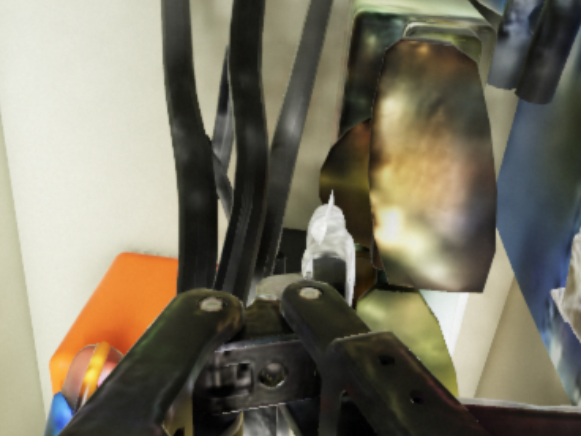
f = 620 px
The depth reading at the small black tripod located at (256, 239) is 0.190 m.
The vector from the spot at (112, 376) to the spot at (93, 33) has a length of 0.284 m.
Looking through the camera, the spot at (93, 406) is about 0.089 m away.
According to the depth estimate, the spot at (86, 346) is 0.311 m from the camera.
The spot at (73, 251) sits 0.412 m from the camera.
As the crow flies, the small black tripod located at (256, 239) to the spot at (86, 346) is 0.162 m.
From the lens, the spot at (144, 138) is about 0.367 m away.
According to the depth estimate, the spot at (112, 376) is 0.096 m from the camera.
